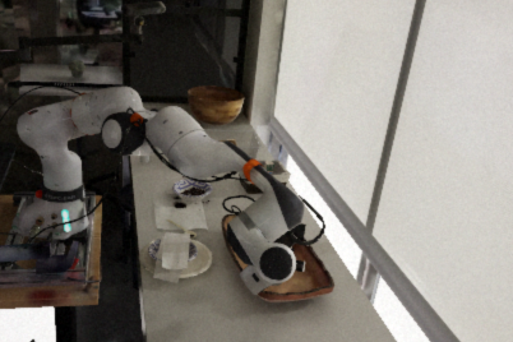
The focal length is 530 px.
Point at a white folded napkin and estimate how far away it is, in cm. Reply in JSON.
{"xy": [172, 246], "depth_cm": 162.8}
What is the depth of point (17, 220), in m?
1.629
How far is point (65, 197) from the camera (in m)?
1.557
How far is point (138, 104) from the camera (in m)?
1.348
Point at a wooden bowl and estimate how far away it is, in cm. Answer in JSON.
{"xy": [203, 104], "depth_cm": 267.2}
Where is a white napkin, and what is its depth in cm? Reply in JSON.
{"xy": [194, 215], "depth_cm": 190.6}
